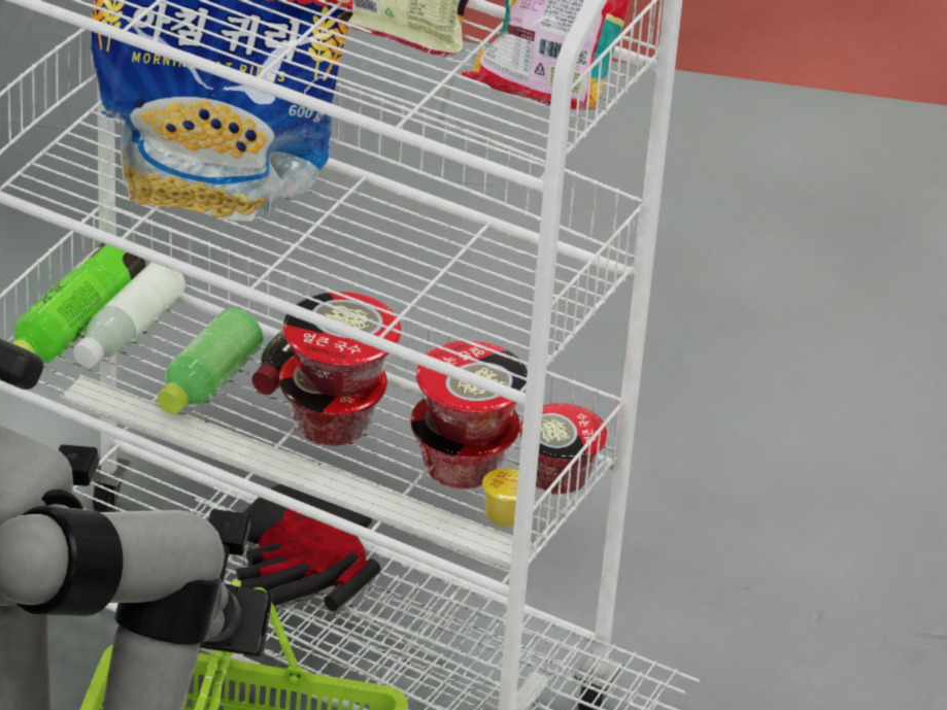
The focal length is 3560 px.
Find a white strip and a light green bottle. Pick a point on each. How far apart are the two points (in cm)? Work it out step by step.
White strip: at (223, 440), depth ≈ 399.5 cm
Light green bottle: at (220, 349), depth ≈ 404.0 cm
Gap across the image ≈ 10.3 cm
Depth gap = 404.0 - 399.5 = 4.5 cm
Straight-line distance = sqrt(gap across the image^2 + depth gap^2) = sqrt(10.3^2 + 4.5^2) = 11.2 cm
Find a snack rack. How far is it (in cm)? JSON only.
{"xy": [523, 516], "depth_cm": 375.3}
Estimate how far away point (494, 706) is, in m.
4.07
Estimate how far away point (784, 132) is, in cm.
518.1
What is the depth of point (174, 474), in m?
4.53
